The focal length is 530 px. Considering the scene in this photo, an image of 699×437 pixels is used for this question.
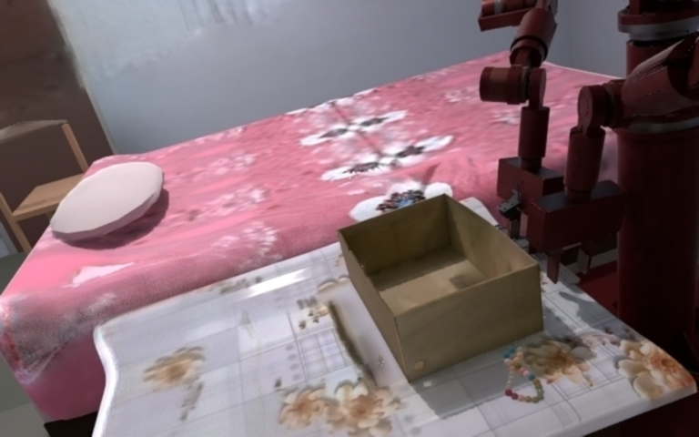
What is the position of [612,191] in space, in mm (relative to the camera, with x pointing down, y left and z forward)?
(-41, -397, 806)

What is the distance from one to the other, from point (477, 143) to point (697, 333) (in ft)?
2.40

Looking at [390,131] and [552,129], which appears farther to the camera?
[390,131]

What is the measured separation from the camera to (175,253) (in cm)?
124.5

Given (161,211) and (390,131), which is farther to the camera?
(390,131)

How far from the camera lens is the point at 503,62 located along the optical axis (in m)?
2.31

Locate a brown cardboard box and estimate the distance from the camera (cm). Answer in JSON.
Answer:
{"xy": [422, 277], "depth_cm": 100.9}

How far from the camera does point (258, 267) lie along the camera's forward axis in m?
1.18

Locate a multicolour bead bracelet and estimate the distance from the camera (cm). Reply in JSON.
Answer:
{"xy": [512, 362], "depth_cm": 75.2}

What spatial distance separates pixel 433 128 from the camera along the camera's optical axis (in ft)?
5.83

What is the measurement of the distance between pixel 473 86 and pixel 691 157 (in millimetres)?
1378

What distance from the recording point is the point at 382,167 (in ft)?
5.19

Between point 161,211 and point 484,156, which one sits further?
point 161,211

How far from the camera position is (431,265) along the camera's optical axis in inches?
40.88

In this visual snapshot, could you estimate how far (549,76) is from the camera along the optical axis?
2024 mm

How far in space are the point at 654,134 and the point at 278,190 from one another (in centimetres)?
102.1

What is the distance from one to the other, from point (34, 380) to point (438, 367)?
89.6 centimetres

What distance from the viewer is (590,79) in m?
1.86

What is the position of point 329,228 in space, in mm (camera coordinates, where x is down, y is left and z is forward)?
(24, 47, 1212)
